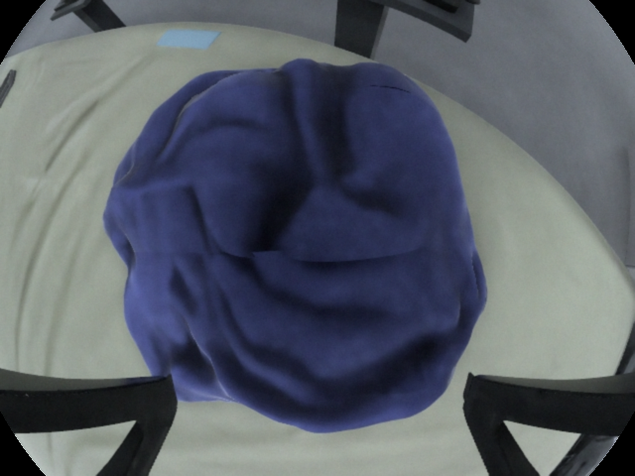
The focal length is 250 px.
Question: What is the Euclidean distance between the blue shirt at (351,301) and the point at (230,213)? Reply in plain English.
Answer: Measured in 3D, the distance from the blue shirt at (351,301) to the point at (230,213) is 1.9 inches.

Question: What is the Euclidean distance between the point at (407,389) and the point at (391,450)? Reply in plain English.
Answer: Measured in 3D, the distance from the point at (407,389) to the point at (391,450) is 5.5 inches.

Question: What is the Euclidean distance between the point at (444,340) and the point at (123,151)? Reply in plain English.
Answer: Measured in 3D, the distance from the point at (444,340) to the point at (123,151) is 10.2 inches.

Question: What is the Euclidean distance between the point at (266,425) and the point at (153,262)? Reply in plain English.
Answer: Measured in 3D, the distance from the point at (266,425) to the point at (153,262) is 5.8 inches.

Question: Compute the depth of the point at (123,151) in camera coordinates. Reply in plain English.
Answer: As far as I can tell, the point at (123,151) is 6.1 inches from the camera.

Question: Of the point at (266,425) and the point at (153,262), which has the smaller depth? Reply in plain English.
Answer: When the point at (266,425) and the point at (153,262) are compared by distance to the camera, the closer is the point at (153,262).

